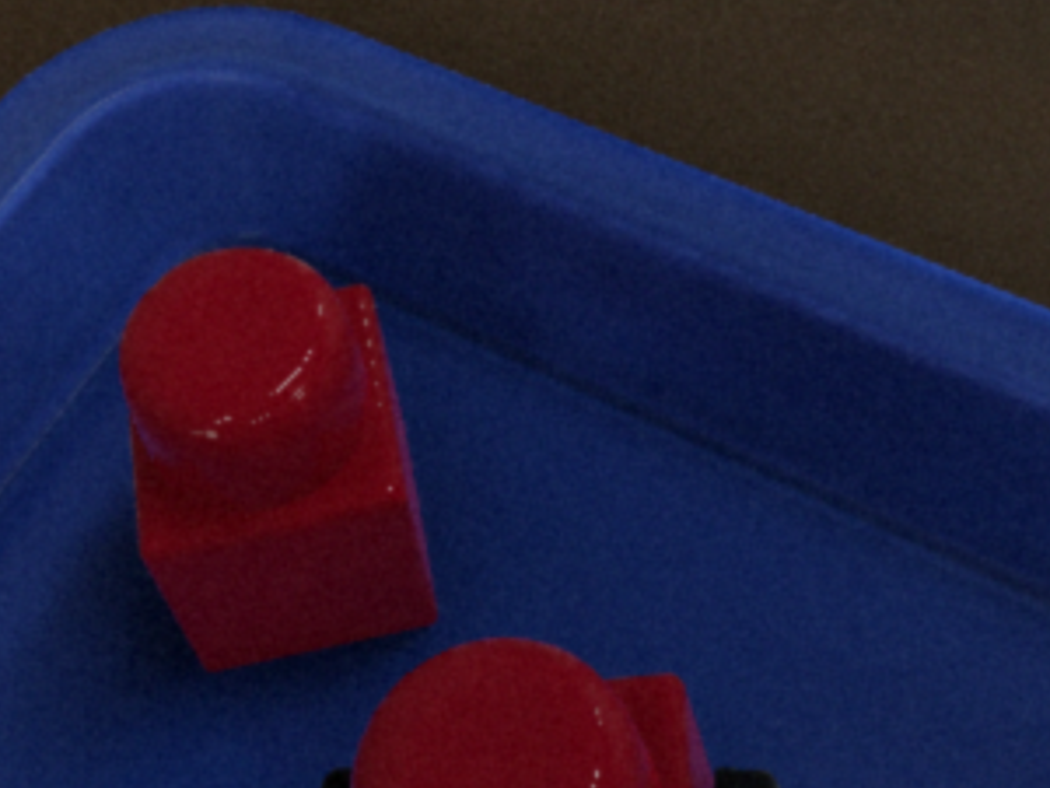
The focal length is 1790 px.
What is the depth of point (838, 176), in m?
0.284
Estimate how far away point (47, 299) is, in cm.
25.8
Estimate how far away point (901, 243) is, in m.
0.276
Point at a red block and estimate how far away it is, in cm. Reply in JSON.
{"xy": [250, 386], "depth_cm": 19.7}
